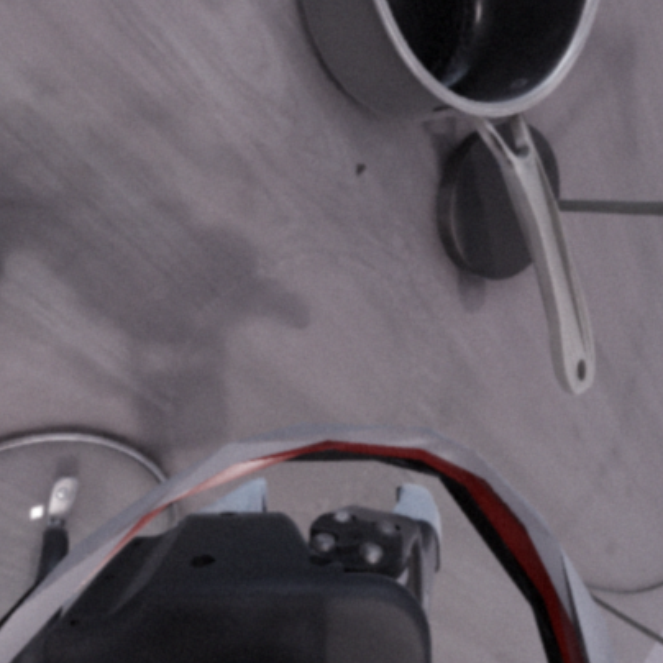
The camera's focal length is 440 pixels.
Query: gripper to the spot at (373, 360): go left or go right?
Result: I'd say right.
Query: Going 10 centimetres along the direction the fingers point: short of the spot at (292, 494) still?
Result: yes
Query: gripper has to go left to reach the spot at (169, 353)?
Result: yes
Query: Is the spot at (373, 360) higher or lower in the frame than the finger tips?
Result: The spot at (373, 360) is higher in the frame.
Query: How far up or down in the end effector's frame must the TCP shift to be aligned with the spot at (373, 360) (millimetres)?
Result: Move the gripper 33 millimetres up.
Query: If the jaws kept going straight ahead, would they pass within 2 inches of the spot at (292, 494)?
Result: no
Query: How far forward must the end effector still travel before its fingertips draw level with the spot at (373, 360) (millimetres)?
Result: 153 millimetres along the approach axis.
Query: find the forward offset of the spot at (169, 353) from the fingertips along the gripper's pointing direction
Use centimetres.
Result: Around 8.2 centimetres forward.
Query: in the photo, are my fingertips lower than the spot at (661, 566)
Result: No.
